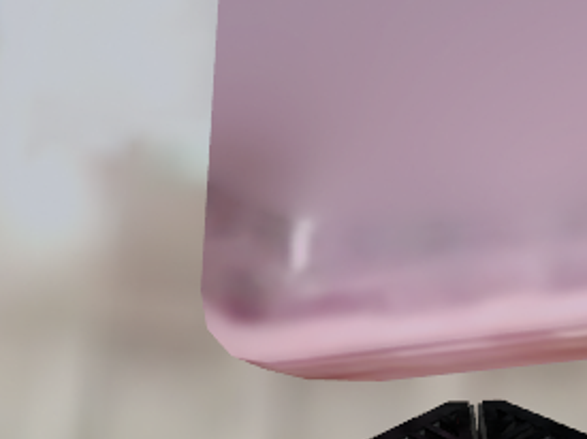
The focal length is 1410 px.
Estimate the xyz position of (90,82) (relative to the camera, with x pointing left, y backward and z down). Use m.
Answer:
(0.032, -0.225, -0.022)

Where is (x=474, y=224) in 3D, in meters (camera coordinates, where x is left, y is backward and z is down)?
(-0.024, -0.189, 0.001)

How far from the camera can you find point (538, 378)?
208mm

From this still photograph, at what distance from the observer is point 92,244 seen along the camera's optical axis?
8.50 inches

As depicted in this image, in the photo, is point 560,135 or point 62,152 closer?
point 560,135

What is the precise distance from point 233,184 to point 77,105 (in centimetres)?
3.0

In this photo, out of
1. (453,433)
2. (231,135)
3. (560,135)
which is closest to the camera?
(453,433)

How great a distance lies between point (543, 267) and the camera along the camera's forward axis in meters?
0.18

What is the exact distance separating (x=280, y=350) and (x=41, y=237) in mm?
43

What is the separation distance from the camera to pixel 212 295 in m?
0.21

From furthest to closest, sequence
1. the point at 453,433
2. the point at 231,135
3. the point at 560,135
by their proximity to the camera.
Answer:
the point at 231,135 → the point at 560,135 → the point at 453,433

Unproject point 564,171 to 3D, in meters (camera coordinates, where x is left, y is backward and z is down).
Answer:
(-0.036, -0.184, -0.006)

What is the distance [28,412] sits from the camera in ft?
0.68

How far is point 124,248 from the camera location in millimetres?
216

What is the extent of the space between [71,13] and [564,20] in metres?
0.08

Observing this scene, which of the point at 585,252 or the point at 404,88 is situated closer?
the point at 585,252

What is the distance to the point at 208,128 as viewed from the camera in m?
0.22

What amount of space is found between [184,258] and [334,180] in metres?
0.03

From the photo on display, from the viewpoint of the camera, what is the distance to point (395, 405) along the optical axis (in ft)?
0.68

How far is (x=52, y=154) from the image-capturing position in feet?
0.72
